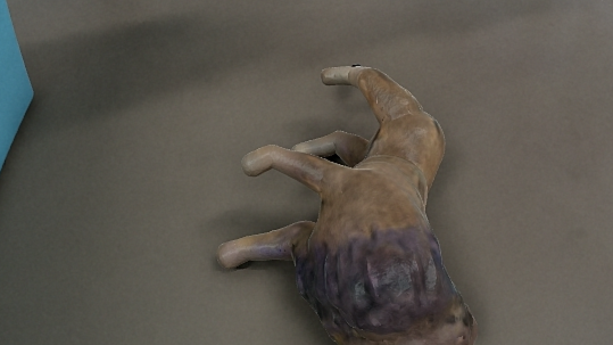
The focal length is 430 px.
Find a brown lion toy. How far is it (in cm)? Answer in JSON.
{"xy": [377, 239], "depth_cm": 10.1}
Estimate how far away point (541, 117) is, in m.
0.19
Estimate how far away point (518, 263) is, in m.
0.14
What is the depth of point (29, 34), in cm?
25.9
